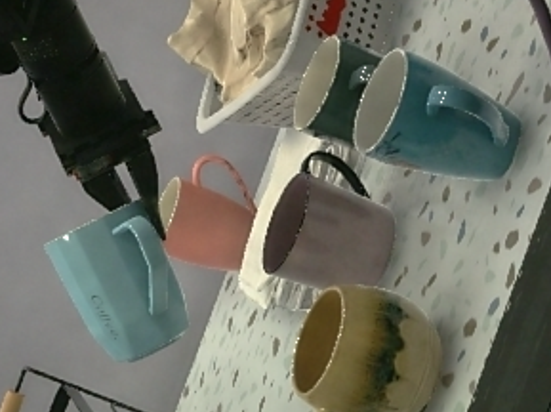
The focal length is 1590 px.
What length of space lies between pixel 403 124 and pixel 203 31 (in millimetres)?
568

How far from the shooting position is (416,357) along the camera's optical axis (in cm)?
111.5

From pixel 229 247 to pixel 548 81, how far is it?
57.4 centimetres

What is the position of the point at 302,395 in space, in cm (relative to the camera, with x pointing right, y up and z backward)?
(1.9, -13.5, -113.5)

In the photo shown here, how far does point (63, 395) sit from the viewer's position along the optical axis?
1.591 m

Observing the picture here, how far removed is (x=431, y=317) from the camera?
119.5cm

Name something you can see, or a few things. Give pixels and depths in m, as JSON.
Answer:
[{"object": "purple cup", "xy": [363, 235], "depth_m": 1.295}, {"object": "light blue cup", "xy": [136, 269], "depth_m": 1.211}, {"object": "tan brown cup", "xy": [387, 346], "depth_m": 1.108}, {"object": "white plastic bin", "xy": [286, 65], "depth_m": 1.444}]

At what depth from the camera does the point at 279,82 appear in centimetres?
148.6

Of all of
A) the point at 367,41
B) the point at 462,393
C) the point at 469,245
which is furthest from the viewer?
the point at 367,41

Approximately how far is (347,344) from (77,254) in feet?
0.766

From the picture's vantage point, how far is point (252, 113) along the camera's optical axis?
158.8cm

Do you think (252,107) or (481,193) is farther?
(252,107)

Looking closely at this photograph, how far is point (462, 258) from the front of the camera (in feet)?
3.869

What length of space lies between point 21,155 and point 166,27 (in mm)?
209

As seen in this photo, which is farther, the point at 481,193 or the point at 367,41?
the point at 367,41

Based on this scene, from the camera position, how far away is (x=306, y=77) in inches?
51.91

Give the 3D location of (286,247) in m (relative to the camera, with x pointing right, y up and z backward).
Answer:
(0.010, -0.035, -1.360)

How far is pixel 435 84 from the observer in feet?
3.680
